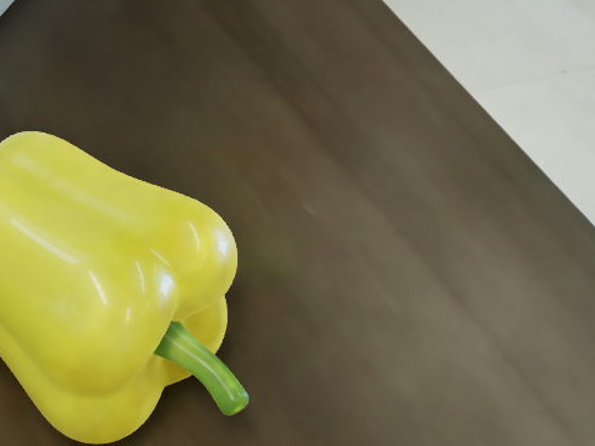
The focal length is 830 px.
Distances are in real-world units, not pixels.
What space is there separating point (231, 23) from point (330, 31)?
3.4 centimetres

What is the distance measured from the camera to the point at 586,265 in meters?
0.237

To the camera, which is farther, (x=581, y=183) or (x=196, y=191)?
(x=581, y=183)

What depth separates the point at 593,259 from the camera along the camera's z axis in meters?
0.239

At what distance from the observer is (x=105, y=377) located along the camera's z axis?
0.451 feet

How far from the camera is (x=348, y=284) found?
0.208m

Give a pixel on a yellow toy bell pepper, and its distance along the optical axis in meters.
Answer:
(151, 312), 0.137 meters

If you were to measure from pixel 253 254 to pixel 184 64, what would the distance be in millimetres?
70

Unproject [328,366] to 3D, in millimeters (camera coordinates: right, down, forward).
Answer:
(7, 33, 191)

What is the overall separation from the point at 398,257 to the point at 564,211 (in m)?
0.061

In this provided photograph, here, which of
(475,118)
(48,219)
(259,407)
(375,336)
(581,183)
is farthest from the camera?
(581,183)

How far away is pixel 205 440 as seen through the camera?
0.559ft

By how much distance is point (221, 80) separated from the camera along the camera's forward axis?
0.797ft

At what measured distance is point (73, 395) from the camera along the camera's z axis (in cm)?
14.2

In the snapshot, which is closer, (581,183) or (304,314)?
(304,314)

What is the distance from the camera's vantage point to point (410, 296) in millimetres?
211

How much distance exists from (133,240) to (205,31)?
0.129m

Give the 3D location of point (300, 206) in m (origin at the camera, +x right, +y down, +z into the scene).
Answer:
(0.001, -0.004, 0.220)
